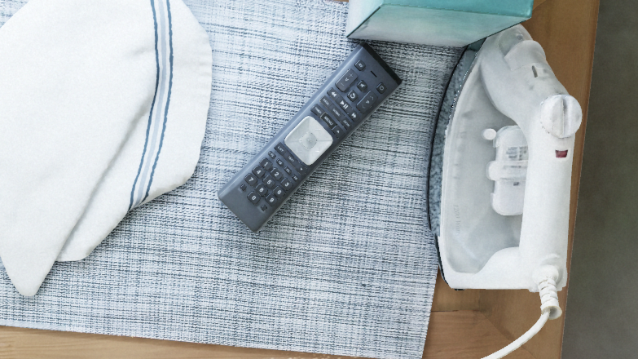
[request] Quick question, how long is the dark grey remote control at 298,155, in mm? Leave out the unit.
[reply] 187
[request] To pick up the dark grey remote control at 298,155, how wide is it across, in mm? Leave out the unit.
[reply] 48
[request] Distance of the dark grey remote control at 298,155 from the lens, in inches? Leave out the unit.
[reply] 22.3
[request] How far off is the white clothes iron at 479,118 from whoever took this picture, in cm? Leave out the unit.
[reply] 55.2
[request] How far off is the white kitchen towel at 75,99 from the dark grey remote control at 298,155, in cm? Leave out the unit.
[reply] 20.3
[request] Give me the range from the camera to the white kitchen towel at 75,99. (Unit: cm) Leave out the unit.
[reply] 56.3
